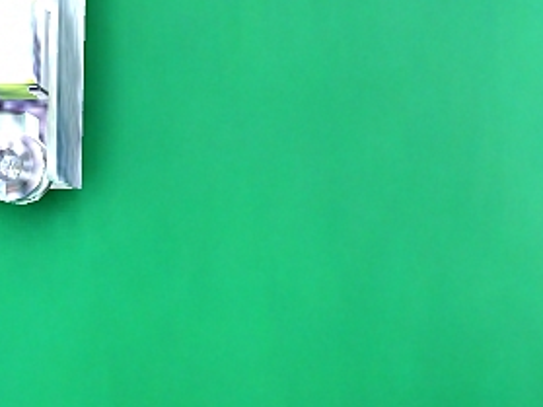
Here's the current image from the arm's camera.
Operator: Is it more than 5 inches from the camera to the point at x=160, y=110?
Robot: yes
Operator: How far away does the point at x=345, y=199 sit from the point where this was shot?
Robot: roughly 9.8 inches
Operator: what is distance between the point at x=446, y=135 and the point at x=267, y=236
Robot: roughly 2.4 inches
Operator: the depth at the point at x=440, y=207?
Robot: roughly 9.8 inches
